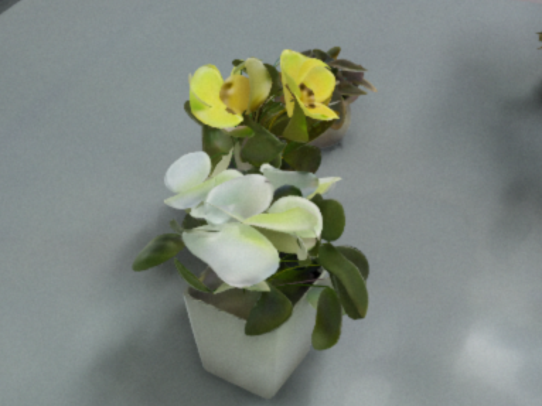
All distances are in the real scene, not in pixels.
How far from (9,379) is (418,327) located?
27.4 cm

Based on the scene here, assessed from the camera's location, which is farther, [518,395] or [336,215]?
[518,395]

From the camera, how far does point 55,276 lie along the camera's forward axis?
2.116ft

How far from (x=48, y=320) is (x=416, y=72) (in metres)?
0.468

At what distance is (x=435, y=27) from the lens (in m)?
0.979

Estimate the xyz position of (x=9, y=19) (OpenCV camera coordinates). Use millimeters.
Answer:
(-298, -209, 1001)

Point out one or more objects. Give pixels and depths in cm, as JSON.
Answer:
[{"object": "white flowers", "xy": [237, 337], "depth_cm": 52.3}, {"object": "yellow flowers", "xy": [237, 133], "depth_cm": 56.3}]

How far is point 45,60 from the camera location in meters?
0.920

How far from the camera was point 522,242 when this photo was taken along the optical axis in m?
0.675

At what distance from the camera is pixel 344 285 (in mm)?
485

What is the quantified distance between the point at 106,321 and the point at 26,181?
0.633 ft

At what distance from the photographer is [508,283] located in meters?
0.637

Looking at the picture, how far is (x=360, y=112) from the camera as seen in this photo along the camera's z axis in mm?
832

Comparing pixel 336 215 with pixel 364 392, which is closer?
pixel 336 215

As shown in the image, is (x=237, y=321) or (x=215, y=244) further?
(x=237, y=321)

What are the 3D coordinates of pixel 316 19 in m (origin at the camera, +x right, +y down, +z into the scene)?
(0.051, -0.208, 0.998)

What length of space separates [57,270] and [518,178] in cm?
38.5

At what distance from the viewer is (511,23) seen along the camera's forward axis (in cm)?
98.7
